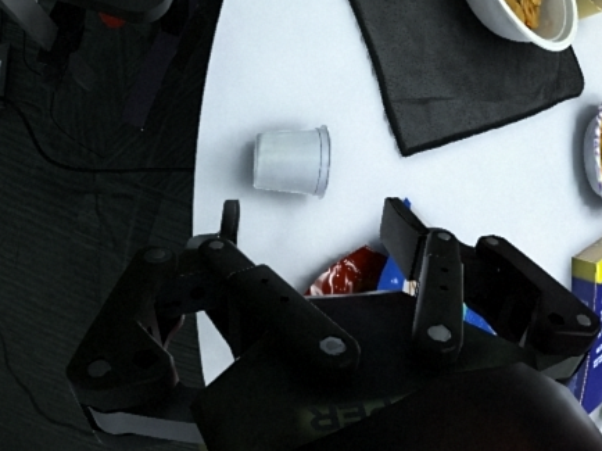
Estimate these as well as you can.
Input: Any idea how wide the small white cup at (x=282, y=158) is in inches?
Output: ~1.9 inches.
